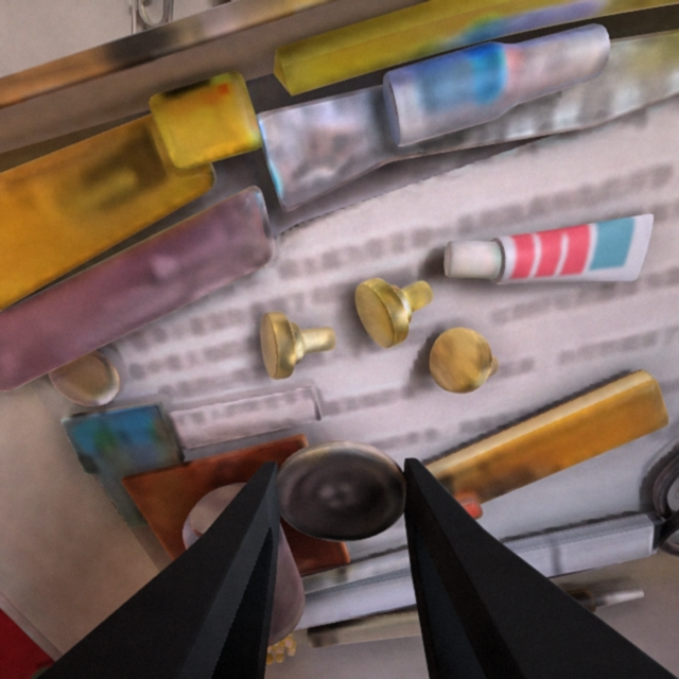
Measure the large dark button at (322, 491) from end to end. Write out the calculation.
Real size ≈ 3.1 cm
Edge pixels: (277, 491), (406, 491)
Size in pixels = 406 - 277 = 129 px
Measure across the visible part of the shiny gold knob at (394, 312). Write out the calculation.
Real size ≈ 1.5 cm
Edge pixels: (394, 285), (394, 346)
Size in pixels = 346 - 285 = 61 px
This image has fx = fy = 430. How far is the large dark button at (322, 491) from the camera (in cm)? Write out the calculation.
Depth = focal length · real size / size in pixels = 430 · 3.1 / 129 = 10.3 cm
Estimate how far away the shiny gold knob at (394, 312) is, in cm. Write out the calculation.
Depth = focal length · real size / size in pixels = 430 · 1.5 / 61 = 10.6 cm
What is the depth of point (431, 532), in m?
0.078
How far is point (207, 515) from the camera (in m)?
0.122
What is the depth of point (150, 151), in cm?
8.6
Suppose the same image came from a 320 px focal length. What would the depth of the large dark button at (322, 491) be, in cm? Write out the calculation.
Depth = focal length · real size / size in pixels = 320 · 3.1 / 129 = 7.7 cm
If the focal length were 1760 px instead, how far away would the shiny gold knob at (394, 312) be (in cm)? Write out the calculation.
Depth = focal length · real size / size in pixels = 1760 · 1.5 / 61 = 43.3 cm
